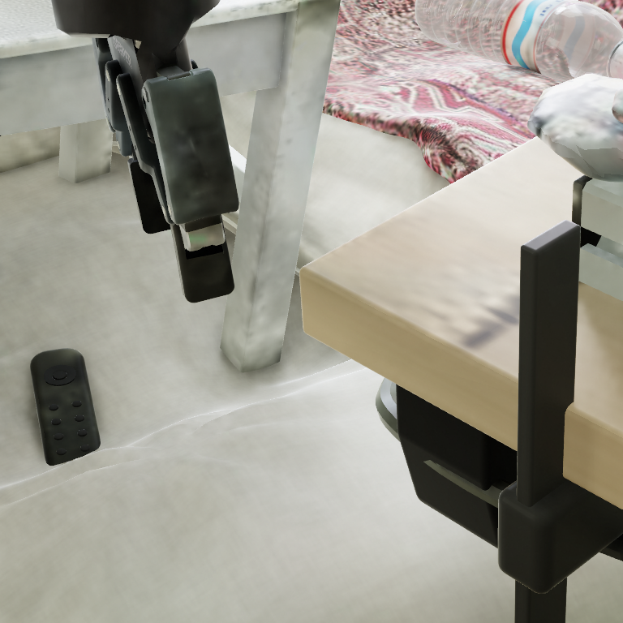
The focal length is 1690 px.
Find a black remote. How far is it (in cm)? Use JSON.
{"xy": [68, 423], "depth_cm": 104.6}
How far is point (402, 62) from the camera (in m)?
1.264
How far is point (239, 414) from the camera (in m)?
0.978
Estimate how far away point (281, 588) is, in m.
0.868
